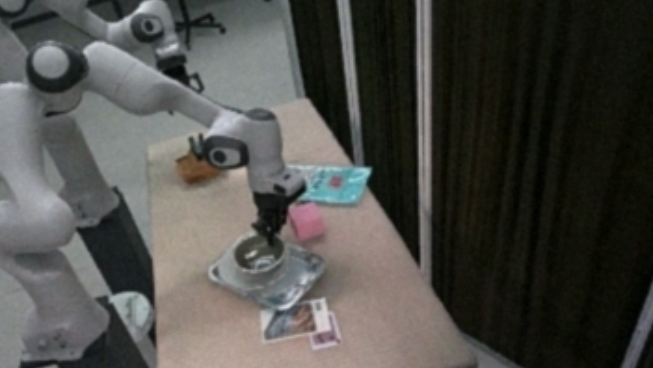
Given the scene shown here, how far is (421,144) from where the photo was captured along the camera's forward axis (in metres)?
1.58

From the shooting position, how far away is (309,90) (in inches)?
96.62

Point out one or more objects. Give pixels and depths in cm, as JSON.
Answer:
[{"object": "printed card", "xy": [285, 324], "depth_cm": 116.9}, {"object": "small steel bowl", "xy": [266, 259], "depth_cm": 132.9}]

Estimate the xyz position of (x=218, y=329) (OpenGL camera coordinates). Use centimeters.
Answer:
(-24.5, -33.1, -117.7)

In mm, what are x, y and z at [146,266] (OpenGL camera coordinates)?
(-613, -281, -1740)

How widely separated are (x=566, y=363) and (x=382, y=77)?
0.97 m

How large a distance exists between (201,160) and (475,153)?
77.0 cm

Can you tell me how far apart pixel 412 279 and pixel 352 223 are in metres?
0.24

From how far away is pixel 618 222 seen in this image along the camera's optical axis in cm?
125.3

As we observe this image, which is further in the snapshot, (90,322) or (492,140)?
(492,140)

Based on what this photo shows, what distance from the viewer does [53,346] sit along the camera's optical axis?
114.1 centimetres

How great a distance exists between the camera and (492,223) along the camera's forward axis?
5.010ft

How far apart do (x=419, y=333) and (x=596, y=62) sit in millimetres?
607

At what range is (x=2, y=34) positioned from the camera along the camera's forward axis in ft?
4.01

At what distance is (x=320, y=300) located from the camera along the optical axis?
121.4cm

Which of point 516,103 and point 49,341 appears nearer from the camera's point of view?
point 49,341

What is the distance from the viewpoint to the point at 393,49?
160.0 centimetres

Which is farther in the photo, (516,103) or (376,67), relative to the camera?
(376,67)
